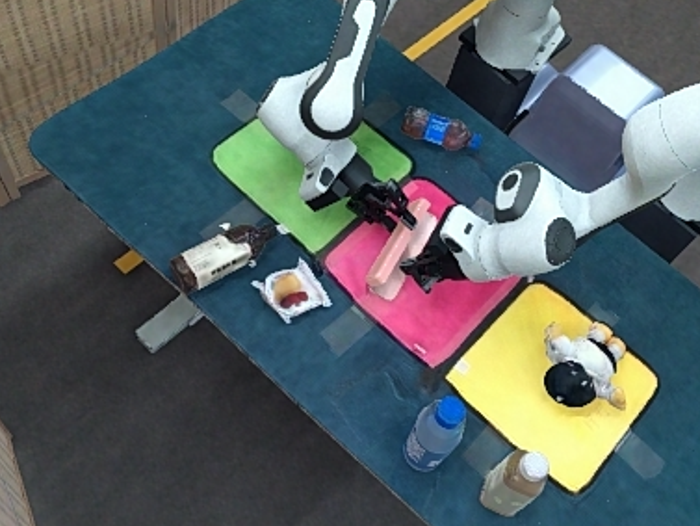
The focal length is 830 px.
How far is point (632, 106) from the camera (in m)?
1.767
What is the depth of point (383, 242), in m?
1.508
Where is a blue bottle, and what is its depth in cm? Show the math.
Pixel: (424, 437)
Opposite edges: (414, 425), (450, 451)
Size in pixels = sqrt((450 - 414)^2 + (451 - 425)^2) = 44 px
Physical size ≈ 6.5 cm
Depth = focal length * physical size / size in pixels = 830 * 6.5 / 44 = 122.6 cm
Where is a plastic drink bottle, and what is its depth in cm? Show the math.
Pixel: (446, 136)
Opposite edges: (404, 118), (471, 140)
Size in pixels = sqrt((471 - 404)^2 + (140 - 118)^2) = 71 px
Physical size ≈ 13.9 cm
Depth = focal length * physical size / size in pixels = 830 * 13.9 / 71 = 162.5 cm
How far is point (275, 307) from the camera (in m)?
1.379
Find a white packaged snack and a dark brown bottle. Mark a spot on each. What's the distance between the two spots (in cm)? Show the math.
White packaged snack: pixel (292, 298), depth ≈ 139.0 cm
Dark brown bottle: pixel (216, 259), depth ≈ 136.8 cm
Gap in the image plane ≈ 14.0 cm
Depth gap = 139.0 - 136.8 = 2.2 cm
Distance = sqrt(gap in the image plane^2 + depth gap^2) = sqrt(14.0^2 + 2.2^2) = 14.2 cm
